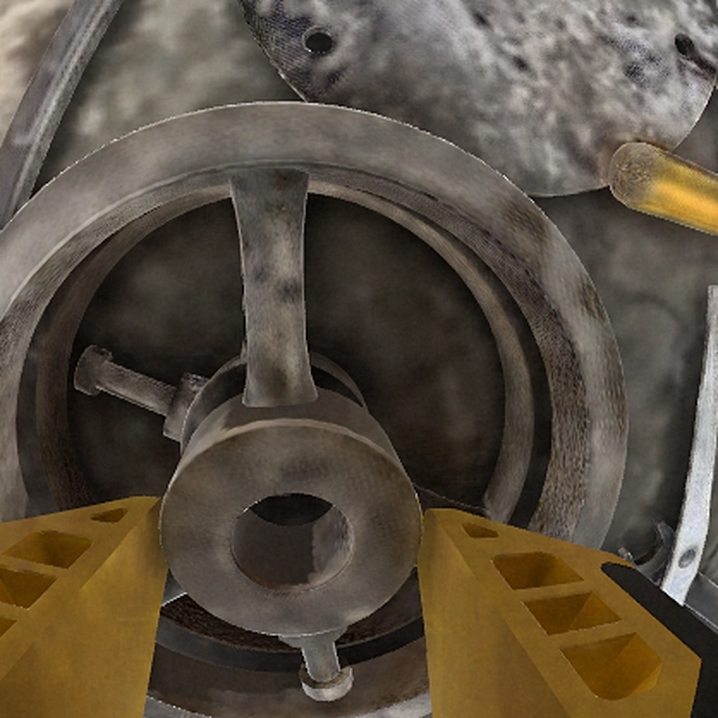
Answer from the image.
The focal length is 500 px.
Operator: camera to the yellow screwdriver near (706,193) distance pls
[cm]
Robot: 10.9 cm.
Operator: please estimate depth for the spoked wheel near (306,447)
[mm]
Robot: 78 mm.
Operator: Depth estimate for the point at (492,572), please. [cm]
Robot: 6.5 cm.
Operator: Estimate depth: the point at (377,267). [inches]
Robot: 4.9 in.
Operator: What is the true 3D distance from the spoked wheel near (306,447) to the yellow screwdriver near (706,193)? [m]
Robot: 0.124 m.
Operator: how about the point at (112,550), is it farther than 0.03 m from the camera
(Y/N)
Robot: Y.
